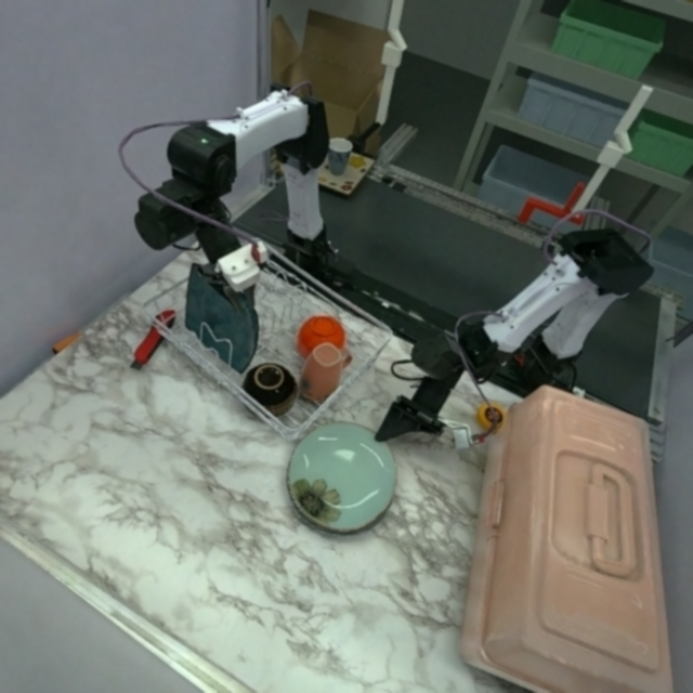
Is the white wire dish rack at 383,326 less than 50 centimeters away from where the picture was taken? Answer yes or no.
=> no
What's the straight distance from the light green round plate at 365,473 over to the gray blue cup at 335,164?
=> 95.3 centimeters
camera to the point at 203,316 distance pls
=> 93.0 centimeters, roughly.
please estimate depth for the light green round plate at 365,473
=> Around 83.5 centimeters.
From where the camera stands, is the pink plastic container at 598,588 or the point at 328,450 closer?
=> The pink plastic container at 598,588 is nearer the lens.
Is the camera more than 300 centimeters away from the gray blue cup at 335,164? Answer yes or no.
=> no
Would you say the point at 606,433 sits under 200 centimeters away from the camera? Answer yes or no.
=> yes
